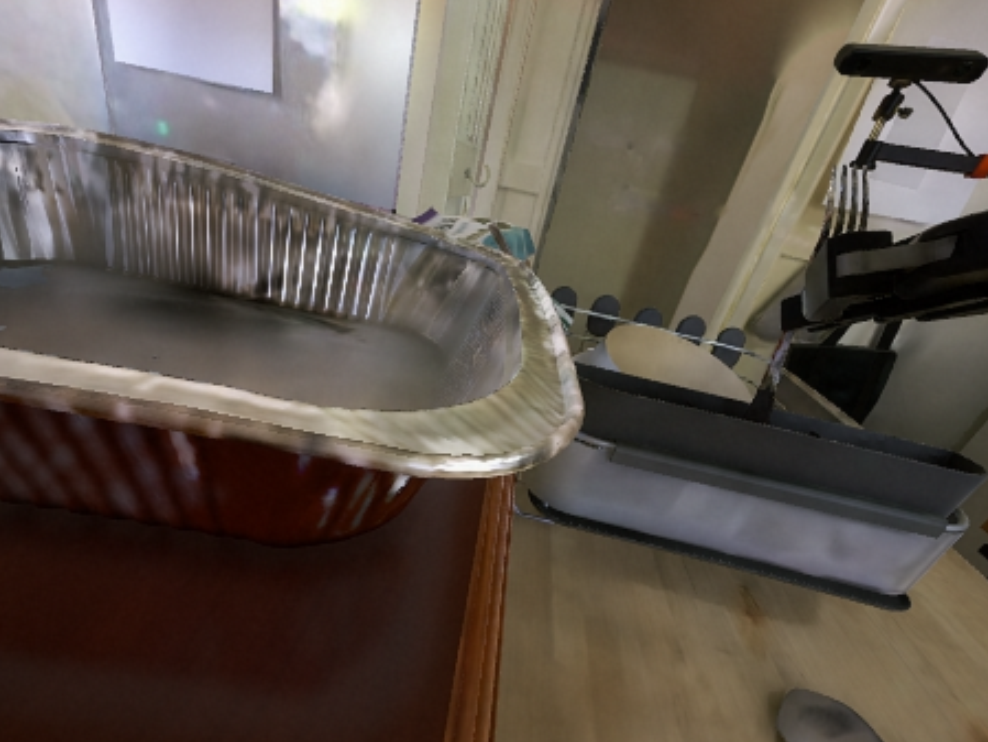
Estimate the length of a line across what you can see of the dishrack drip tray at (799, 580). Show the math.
Physical size ≈ 28.4 cm
Edge pixels: (532, 504), (908, 607)
Size in the image = √((908 − 532)² + (607 − 504)²) = 390 px
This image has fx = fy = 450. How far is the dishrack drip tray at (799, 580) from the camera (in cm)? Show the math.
Distance from the camera = focal length × physical size ÷ size in the image = 450 × 28.4 ÷ 390 = 32.8 cm
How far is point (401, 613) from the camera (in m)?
0.124
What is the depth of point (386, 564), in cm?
13.7
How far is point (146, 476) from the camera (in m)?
0.110
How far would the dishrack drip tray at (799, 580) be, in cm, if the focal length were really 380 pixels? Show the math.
Distance from the camera = focal length × physical size ÷ size in the image = 380 × 28.4 ÷ 390 = 27.7 cm
